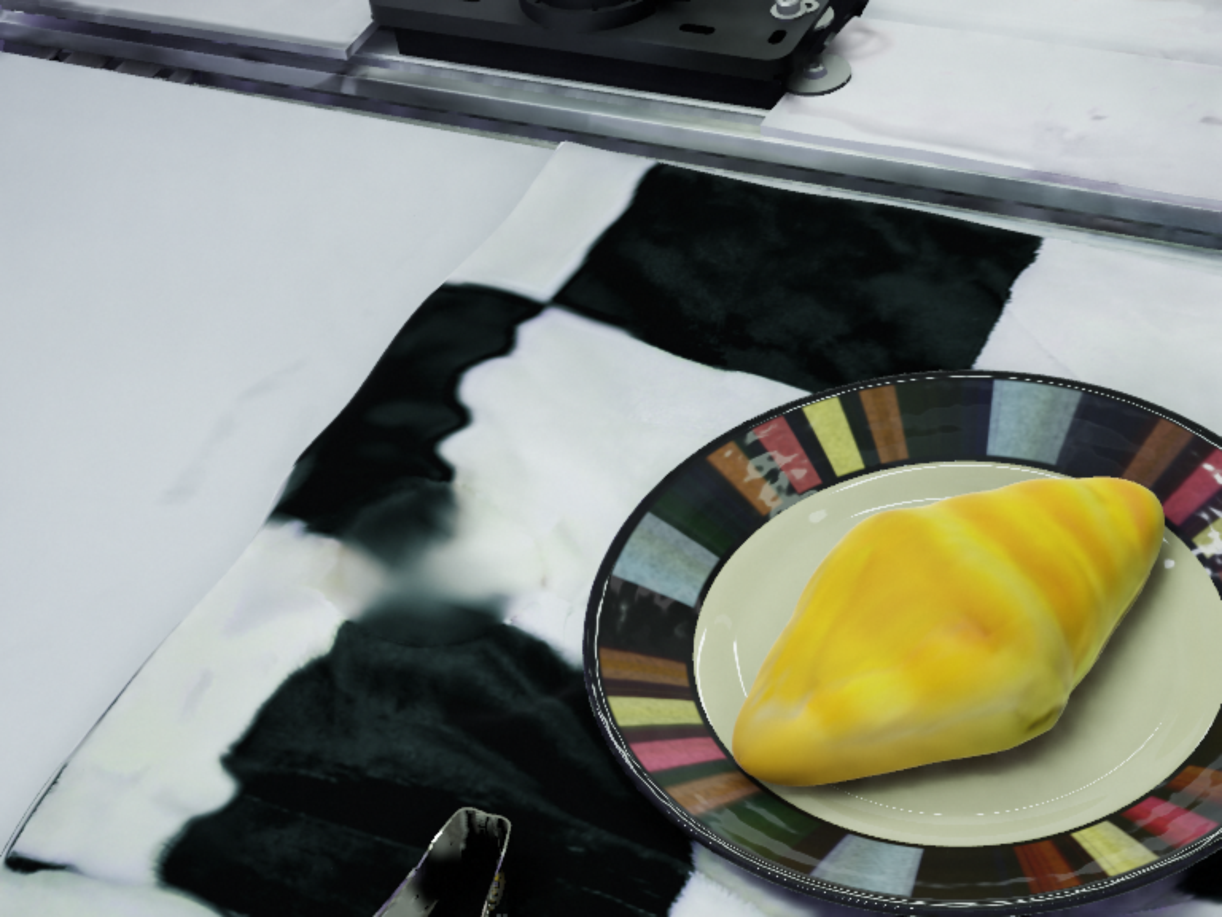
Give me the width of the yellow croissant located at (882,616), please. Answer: 7.5 centimeters
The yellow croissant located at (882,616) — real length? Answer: 12.1 centimeters
